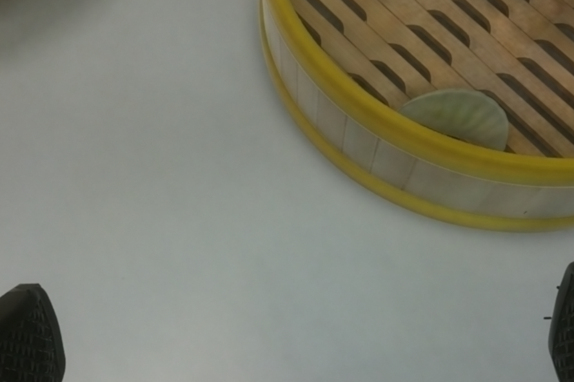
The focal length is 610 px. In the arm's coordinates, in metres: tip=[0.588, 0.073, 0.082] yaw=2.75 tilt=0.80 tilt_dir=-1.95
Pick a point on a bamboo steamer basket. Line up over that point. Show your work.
Bamboo steamer basket: pixel (331, 117)
Going straight down, the gripper lands at: (299, 378)
Gap right in the image ≈ 0.020 m
Gap up in the image ≈ 0.114 m
Image right, in the arm's axes = (cos(yaw), sin(yaw)) = (cos(2.75), sin(2.75)) = (-0.924, 0.382)
Image up, in the arm's axes = (-sin(yaw), cos(yaw)) = (-0.382, -0.924)
Move = gap right × image right + gap up × image up = 0.020 × (-0.924, 0.382) + 0.114 × (-0.382, -0.924) = (-0.062, -0.098) m
Goal = tip + move = (0.588, 0.073) + (-0.062, -0.098) = (0.526, -0.025) m
Distance to move = √((-0.062)² + (-0.098)²) = 0.116 m
Lined up before the move (within 0.02 m)? 0.116 ≥ 0.02, so no
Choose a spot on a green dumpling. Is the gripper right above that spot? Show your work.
Green dumpling: pixel (481, 113)
Going straight down, the gripper lands at: (299, 378)
Gap right in the image ≈ 0.088 m
Gap up in the image ≈ 0.113 m
Image right, in the arm's axes = (cos(yaw), sin(yaw)) = (cos(2.75), sin(2.75)) = (-0.924, 0.382)
Image up, in the arm's axes = (-sin(yaw), cos(yaw)) = (-0.382, -0.924)
Move = gap right × image right + gap up × image up = 0.088 × (-0.924, 0.382) + 0.113 × (-0.382, -0.924) = (-0.124, -0.071) m
Goal = tip + move = (0.588, 0.073) + (-0.124, -0.071) = (0.464, 0.002) m
Distance to move = √((-0.124)² + (-0.071)²) = 0.143 m
Lined up (within 0.02 m)? 0.143 ≥ 0.02, so no
